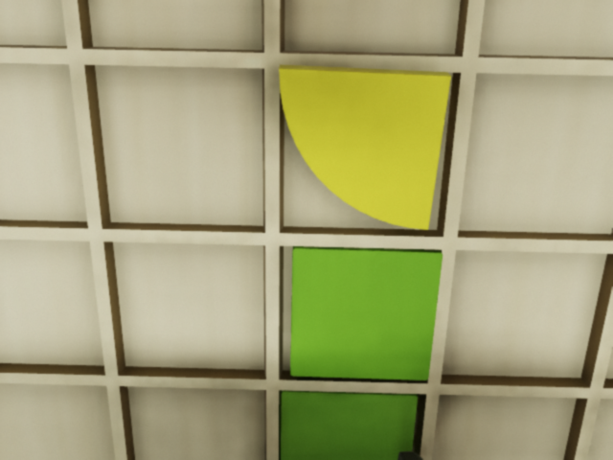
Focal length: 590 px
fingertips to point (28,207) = 6.9 centimeters.
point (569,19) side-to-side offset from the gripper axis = Right by 3.9 centimeters.
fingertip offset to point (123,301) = Left by 3.2 centimeters; up by 3.3 centimeters; forward by 0.9 centimeters.
